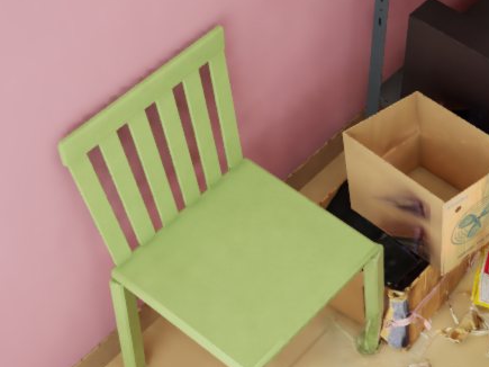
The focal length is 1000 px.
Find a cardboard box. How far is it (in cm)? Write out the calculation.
Location: (440, 167)
Opposite edges: (387, 233), (468, 122)
Apparent span = sqrt((468 - 387)^2 + (233 - 122)^2) = 137 px
Real span: about 34.9 cm
Depth = focal length * real span / apparent span = 1000 * 34.9 / 137 = 254.7 cm
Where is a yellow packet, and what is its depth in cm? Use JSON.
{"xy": [487, 294], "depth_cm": 265.7}
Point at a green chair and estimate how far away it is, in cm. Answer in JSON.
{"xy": [210, 270], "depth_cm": 214.1}
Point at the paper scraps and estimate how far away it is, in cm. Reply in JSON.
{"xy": [473, 323], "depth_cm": 260.3}
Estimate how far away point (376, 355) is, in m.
2.548
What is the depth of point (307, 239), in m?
2.204
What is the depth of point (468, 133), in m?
2.350
